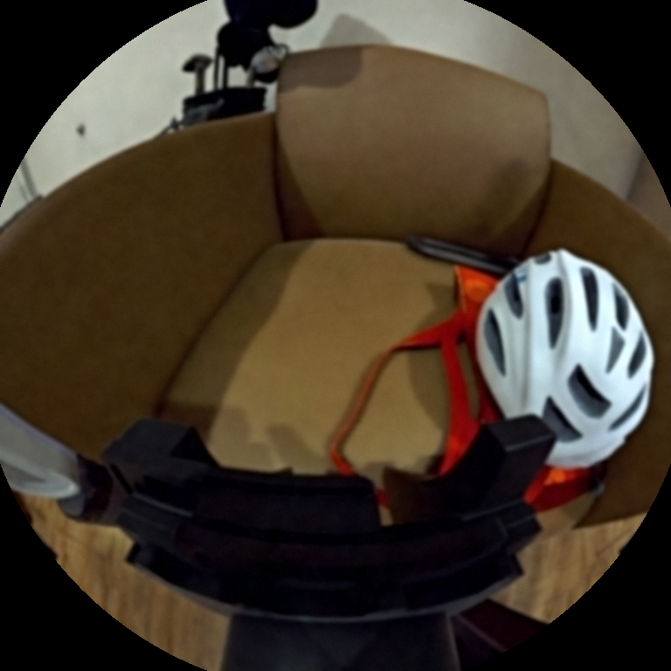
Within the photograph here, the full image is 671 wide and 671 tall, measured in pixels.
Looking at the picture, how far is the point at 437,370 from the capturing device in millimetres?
241

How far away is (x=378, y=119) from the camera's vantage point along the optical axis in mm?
309

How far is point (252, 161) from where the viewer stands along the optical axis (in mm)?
326

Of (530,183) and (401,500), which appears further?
(530,183)

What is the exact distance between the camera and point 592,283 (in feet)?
0.391

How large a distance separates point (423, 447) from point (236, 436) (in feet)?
0.547

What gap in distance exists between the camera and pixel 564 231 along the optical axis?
275mm

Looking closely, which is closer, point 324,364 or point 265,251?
point 324,364

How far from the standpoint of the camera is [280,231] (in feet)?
1.694

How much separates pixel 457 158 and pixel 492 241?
18.8cm

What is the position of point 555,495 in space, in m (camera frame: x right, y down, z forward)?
(0.203, 0.148, 0.128)

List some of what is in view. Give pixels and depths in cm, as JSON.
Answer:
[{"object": "dark u-shaped bar", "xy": [461, 259], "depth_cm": 35.8}, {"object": "golf clubs", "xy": [266, 64], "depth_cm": 23.9}, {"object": "white helmet", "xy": [593, 314], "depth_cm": 10.7}]

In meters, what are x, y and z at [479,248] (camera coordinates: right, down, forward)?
(0.306, -0.185, 0.443)

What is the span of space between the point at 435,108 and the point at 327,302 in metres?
0.400

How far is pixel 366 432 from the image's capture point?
0.652 feet

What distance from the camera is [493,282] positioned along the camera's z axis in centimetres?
28.3

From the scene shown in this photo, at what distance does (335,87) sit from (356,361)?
18.71 inches

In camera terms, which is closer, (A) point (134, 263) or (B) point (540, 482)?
(B) point (540, 482)
